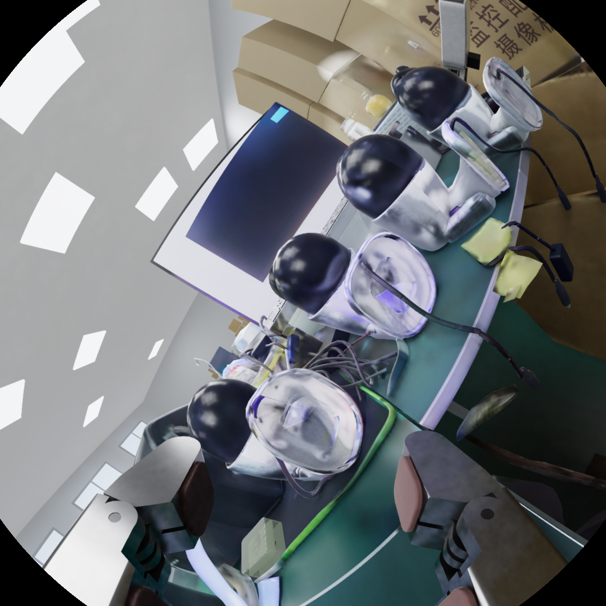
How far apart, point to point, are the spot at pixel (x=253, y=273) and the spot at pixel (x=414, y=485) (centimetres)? About 50.2 cm.
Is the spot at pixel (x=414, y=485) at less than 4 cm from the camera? No.
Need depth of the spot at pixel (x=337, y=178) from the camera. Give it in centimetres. About 28.9 cm.
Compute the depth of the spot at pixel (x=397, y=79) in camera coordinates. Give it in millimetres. About 235 mm.
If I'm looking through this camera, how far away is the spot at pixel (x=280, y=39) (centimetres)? About 89.8 cm.
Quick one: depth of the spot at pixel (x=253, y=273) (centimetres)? About 53.4 cm.
